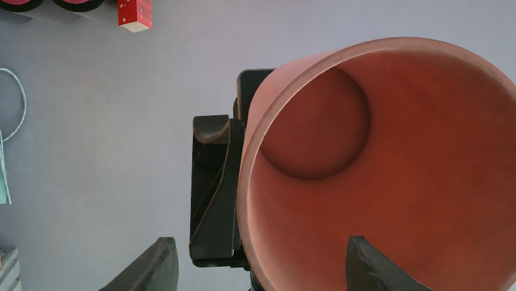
Question: Is the surface at <304, 283> located at the right of the gripper, in this picture?
Answer: yes

Question: How much further along its pointing direction must the tool tip go to reach the level of the surface at <216, 211>? In inches, please. Reply in plain English.
Answer: 3.3 inches or so.

Question: So if I just push forward from here, do I pass within 2 inches of the surface at <361, 116>?
Answer: no

Question: Which way should the end effector shift to line up with the surface at <216, 211>, left or right? Reply in plain English.
Answer: The surface at <216, 211>? left.

Question: How far to go forward till I'm level with the surface at <304, 283>? In inches, please. Reply in plain English.
Answer: 0.6 inches along the approach axis.

